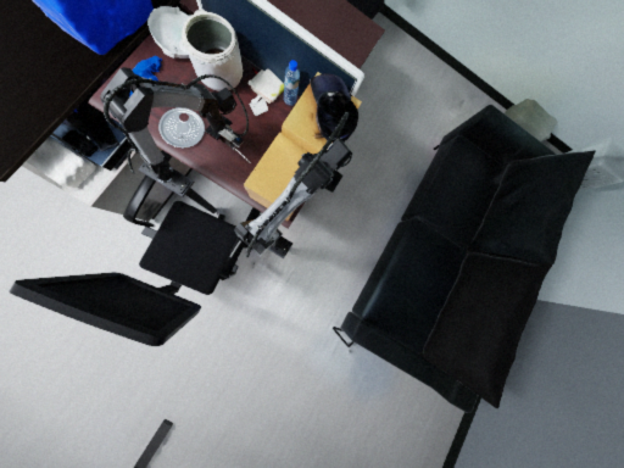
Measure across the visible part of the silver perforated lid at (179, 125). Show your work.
Physical size ≈ 18.8 cm
Edges: (166, 112), (197, 143)
Size in the image = √((197 - 166)² + (143 - 112)²) = 44 px
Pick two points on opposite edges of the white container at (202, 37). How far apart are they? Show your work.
Physical size ≈ 20.4 cm
Edges: (190, 59), (237, 39)
Size in the image = √((237 - 190)² + (59 - 39)²) = 51 px
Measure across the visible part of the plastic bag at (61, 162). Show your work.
Physical size ≈ 15.5 cm
Edges: (51, 178), (71, 148)
Size in the image = √((71 - 51)² + (178 - 148)²) = 36 px
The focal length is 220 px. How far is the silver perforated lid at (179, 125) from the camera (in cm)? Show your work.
Depth = focal length × physical size / size in the image = 220 × 18.8 / 44 = 94.0 cm
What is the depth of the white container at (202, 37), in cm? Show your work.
Depth = focal length × physical size / size in the image = 220 × 20.4 / 51 = 88.0 cm
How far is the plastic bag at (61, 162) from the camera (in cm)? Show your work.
Depth = focal length × physical size / size in the image = 220 × 15.5 / 36 = 94.7 cm
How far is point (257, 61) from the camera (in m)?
1.058
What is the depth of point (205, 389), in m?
1.570
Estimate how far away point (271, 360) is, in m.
1.662
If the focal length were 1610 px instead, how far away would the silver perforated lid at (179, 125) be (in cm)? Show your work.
Depth = focal length × physical size / size in the image = 1610 × 18.8 / 44 = 687.9 cm
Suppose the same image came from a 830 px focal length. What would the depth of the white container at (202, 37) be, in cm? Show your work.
Depth = focal length × physical size / size in the image = 830 × 20.4 / 51 = 332.0 cm
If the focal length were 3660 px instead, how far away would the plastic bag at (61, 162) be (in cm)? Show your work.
Depth = focal length × physical size / size in the image = 3660 × 15.5 / 36 = 1575.8 cm
